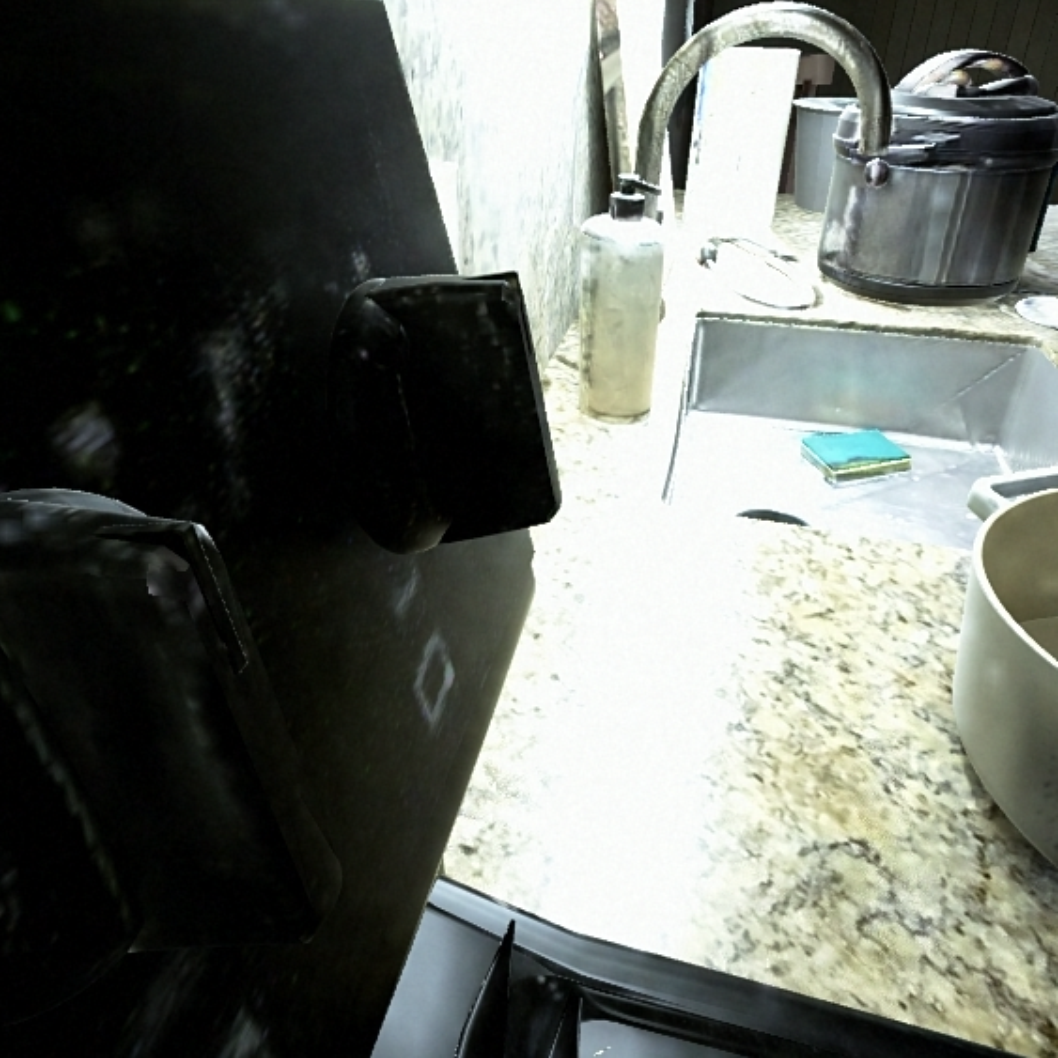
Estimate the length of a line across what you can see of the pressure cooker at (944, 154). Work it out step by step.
Real span ~ 30.9 cm
Opposite edges: (924, 306), (959, 51)
Span in the image = sqrt((959 - 924)**2 + (306 - 51)**2) = 257 px
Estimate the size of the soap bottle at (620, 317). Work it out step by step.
Real span ~ 21.4 cm
Opposite edges: (618, 424), (624, 175)
Span in the image = sqrt((624 - 618)**2 + (424 - 175)**2) = 249 px
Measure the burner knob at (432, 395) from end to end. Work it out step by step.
Real span ~ 4.3 cm
Opposite edges: (409, 276), (460, 541)
Span in the image = sqrt((460 - 409)**2 + (541 - 276)**2) = 270 px
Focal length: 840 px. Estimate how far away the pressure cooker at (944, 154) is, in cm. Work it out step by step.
Depth = focal length * real span / span in the image = 840 * 30.9 / 257 = 101.0 cm
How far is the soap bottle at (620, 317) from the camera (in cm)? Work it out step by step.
Depth = focal length * real span / span in the image = 840 * 21.4 / 249 = 72.2 cm
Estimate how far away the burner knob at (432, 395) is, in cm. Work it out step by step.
Depth = focal length * real span / span in the image = 840 * 4.3 / 270 = 13.4 cm
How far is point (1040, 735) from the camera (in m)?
0.347
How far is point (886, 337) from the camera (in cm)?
102.5
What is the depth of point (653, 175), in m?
0.768
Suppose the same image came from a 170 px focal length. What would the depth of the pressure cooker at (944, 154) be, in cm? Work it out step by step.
Depth = focal length * real span / span in the image = 170 * 30.9 / 257 = 20.4 cm
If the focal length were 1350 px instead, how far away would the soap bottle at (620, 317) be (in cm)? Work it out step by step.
Depth = focal length * real span / span in the image = 1350 * 21.4 / 249 = 116.0 cm
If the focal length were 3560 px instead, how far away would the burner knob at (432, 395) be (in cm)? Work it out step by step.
Depth = focal length * real span / span in the image = 3560 * 4.3 / 270 = 56.7 cm
